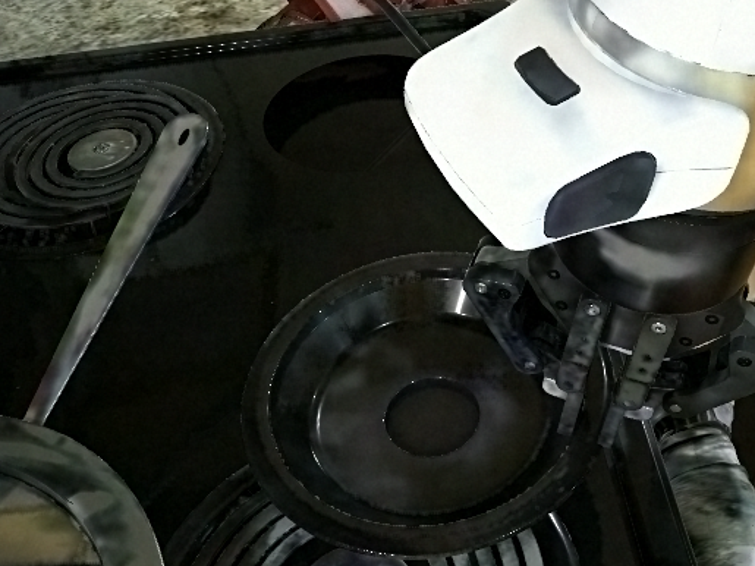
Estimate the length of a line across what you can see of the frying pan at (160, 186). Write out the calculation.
Physical span: about 20.5 cm
Edge pixels: (39, 425), (195, 114)
Apparent span = sqrt((195 - 39)^2 + (425 - 114)^2) = 348 px
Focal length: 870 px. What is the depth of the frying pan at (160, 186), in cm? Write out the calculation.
Depth = focal length * physical span / apparent span = 870 * 20.5 / 348 = 51.2 cm
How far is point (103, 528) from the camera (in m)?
0.41
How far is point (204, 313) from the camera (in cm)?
58.8
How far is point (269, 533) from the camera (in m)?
0.46
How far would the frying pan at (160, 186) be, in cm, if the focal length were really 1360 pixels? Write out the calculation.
Depth = focal length * physical span / apparent span = 1360 * 20.5 / 348 = 80.1 cm
